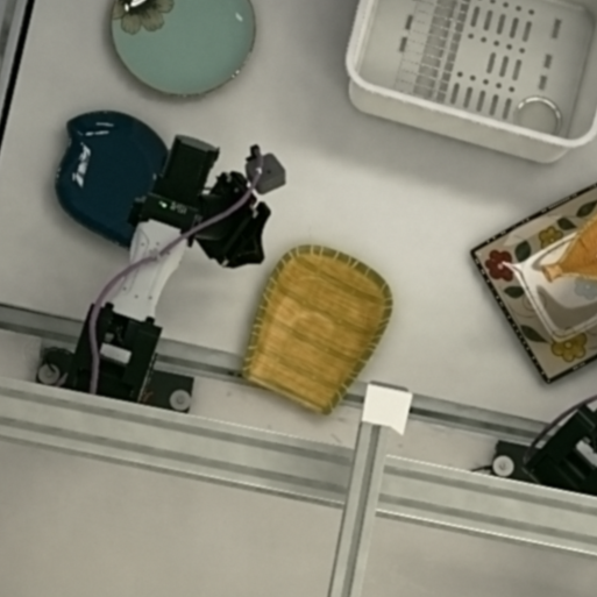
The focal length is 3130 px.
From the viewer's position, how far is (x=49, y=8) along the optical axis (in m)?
4.267

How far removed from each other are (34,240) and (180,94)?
28.1 cm

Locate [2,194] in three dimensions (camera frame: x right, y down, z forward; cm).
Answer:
(-39.6, -13.9, 419.6)

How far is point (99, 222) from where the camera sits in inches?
164.77

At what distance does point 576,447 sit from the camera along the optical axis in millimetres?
3832

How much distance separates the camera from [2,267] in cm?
417.1

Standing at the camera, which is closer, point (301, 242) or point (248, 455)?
point (248, 455)

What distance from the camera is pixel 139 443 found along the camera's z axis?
317.9 cm

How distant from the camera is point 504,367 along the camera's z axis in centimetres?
421.0

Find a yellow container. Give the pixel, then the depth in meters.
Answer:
(318, 327), 4.190 meters

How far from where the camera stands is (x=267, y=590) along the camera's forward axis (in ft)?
13.442

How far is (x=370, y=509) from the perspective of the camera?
310.2 cm

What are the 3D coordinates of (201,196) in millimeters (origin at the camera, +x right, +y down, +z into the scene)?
(-123, -131, 3994)

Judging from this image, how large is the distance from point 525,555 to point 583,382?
9.97 inches

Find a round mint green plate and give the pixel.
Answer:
[168,33]

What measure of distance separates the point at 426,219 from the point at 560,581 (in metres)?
0.524

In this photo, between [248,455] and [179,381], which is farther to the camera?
[179,381]

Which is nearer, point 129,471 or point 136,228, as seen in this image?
point 136,228

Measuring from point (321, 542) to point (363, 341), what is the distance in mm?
276
